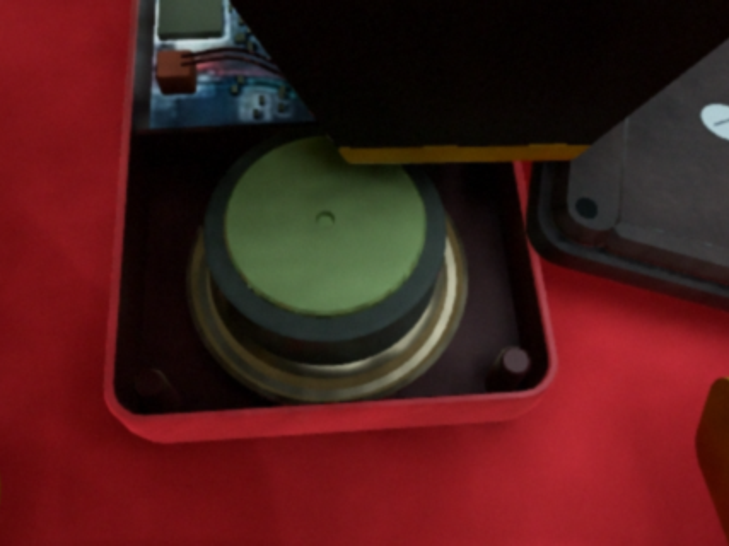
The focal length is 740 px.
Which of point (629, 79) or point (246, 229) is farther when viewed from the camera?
point (246, 229)

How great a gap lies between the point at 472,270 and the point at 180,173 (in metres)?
0.06

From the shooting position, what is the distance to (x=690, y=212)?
0.12m

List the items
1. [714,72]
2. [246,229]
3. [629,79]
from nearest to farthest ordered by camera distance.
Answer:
[629,79], [246,229], [714,72]

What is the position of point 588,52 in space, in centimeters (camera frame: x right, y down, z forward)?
(2.6, -2.5, 8.5)

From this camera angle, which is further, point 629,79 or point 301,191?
point 301,191

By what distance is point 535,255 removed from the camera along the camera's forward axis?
119 millimetres

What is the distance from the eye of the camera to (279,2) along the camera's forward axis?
0.250 ft

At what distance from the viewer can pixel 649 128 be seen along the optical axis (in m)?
0.13

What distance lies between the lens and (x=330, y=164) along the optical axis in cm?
11.6

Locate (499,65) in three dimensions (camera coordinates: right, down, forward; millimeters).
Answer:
(16, -24, 87)

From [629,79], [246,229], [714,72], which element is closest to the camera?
[629,79]

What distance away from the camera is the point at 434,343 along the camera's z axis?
125 millimetres

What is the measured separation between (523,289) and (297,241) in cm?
4.0

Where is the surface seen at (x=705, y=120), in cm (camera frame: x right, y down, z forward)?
(6.0, -2.7, 13.0)

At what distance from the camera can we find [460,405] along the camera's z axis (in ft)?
0.36

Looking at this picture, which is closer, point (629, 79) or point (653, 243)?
point (629, 79)

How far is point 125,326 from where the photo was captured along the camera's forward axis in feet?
0.39

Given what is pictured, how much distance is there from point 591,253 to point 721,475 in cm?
3.7

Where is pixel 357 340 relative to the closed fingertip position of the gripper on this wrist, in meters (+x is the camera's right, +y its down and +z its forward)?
(0.001, -0.010, 0.012)

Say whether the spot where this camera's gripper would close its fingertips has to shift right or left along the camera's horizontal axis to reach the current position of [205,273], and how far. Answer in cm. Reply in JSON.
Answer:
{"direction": "left", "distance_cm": 2.5}

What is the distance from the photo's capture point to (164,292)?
0.13 meters

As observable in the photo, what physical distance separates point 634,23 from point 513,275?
0.06 meters

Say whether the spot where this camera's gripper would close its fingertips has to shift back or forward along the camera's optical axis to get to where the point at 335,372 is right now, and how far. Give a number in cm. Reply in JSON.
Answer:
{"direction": "forward", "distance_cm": 2.2}

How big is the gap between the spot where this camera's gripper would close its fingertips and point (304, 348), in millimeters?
18
